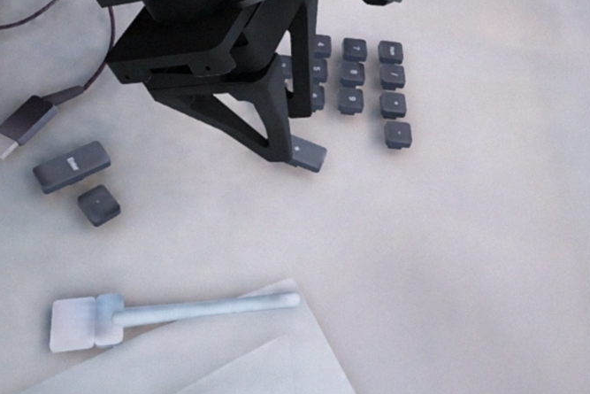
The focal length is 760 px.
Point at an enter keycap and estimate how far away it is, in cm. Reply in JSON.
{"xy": [88, 158], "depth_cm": 39.7}
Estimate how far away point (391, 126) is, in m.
0.449
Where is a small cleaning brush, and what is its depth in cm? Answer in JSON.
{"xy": [90, 318], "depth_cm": 34.9}
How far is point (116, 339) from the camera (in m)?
0.344
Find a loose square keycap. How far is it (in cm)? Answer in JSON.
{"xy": [101, 205], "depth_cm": 38.1}
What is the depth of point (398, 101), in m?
0.463
